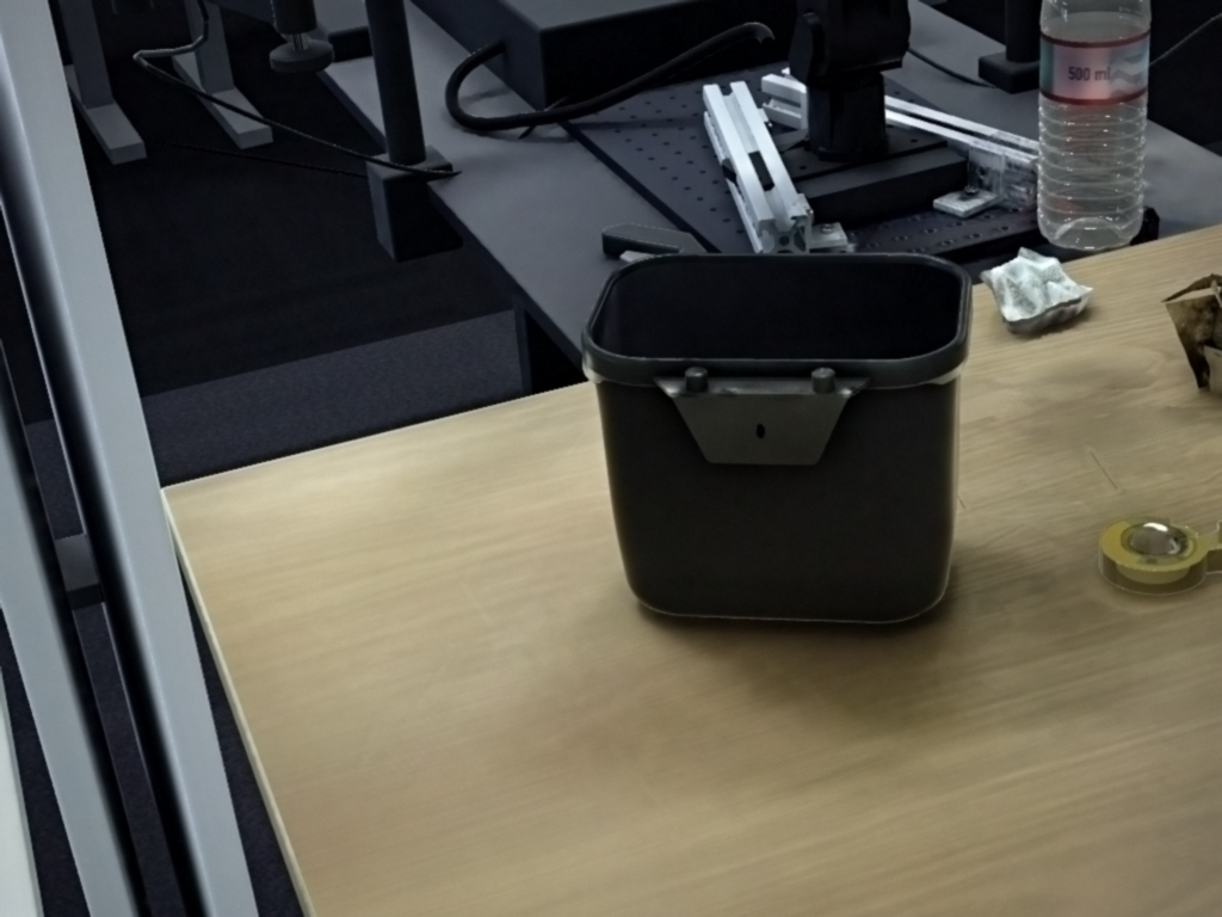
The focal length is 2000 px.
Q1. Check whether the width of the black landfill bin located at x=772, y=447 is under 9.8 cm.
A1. no

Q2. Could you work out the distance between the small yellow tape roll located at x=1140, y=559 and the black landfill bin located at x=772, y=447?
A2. 22.5 cm

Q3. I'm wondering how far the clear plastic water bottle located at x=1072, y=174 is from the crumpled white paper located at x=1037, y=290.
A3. 12.7 cm

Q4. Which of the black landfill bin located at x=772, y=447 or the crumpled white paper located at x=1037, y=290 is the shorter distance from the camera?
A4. the black landfill bin

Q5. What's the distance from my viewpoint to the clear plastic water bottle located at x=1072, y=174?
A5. 120.5 cm

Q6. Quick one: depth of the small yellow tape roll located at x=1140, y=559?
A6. 104.6 cm

